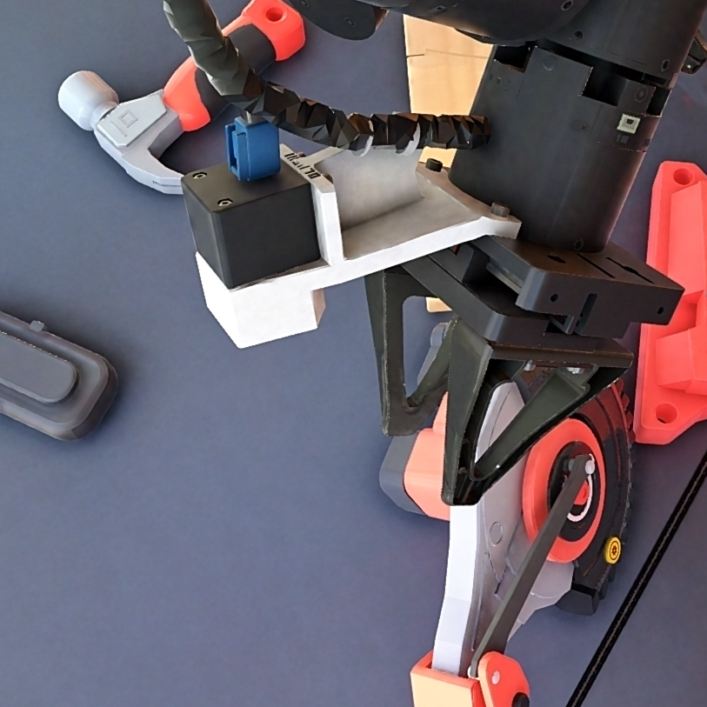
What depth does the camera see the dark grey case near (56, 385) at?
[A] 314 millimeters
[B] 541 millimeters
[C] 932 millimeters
B
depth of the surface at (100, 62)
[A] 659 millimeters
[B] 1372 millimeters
A
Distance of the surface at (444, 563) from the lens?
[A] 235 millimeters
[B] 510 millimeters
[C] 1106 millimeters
B
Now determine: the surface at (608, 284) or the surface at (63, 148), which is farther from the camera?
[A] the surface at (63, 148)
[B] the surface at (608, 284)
A
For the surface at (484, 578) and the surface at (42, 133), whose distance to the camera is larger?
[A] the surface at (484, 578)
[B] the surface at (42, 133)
B
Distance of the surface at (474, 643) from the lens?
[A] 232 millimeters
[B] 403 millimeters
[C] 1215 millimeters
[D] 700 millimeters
B
